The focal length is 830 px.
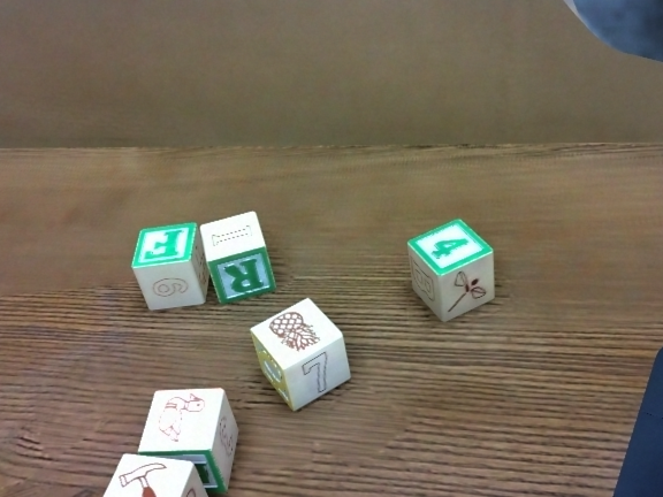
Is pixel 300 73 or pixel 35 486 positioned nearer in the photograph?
pixel 35 486

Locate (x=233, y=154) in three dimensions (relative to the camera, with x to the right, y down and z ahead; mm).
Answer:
(-63, -60, 526)

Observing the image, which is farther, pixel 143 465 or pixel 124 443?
pixel 124 443

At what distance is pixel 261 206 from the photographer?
47.9 centimetres

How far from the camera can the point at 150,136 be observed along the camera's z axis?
1.878 feet

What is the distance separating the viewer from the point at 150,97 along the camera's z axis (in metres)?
0.549

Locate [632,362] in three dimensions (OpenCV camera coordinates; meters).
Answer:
(0.128, 0.049, 0.353)

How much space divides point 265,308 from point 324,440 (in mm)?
88

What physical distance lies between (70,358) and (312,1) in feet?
0.775

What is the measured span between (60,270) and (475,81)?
0.259 m

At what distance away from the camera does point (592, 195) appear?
0.442 meters

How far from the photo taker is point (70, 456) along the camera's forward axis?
1.183 ft

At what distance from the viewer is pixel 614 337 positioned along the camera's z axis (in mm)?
365

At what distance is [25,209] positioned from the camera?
20.21 inches

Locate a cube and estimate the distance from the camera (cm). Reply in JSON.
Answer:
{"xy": [436, 272], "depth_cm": 36.9}

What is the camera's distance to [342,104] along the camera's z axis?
51.1cm

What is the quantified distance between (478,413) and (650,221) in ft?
0.491

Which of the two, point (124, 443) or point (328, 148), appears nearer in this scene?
point (124, 443)
